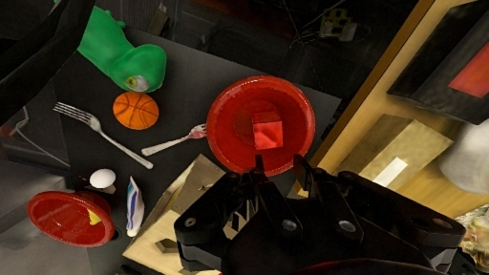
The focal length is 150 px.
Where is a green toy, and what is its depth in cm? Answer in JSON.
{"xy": [108, 51], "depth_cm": 19.8}
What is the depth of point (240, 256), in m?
0.061
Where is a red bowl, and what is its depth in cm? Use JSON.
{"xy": [73, 221], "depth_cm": 38.4}
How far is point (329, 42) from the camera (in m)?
0.853
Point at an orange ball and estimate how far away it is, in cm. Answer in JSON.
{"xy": [137, 104], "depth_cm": 22.8}
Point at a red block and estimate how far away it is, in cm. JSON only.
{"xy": [269, 134], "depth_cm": 24.8}
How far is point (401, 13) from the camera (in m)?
0.797
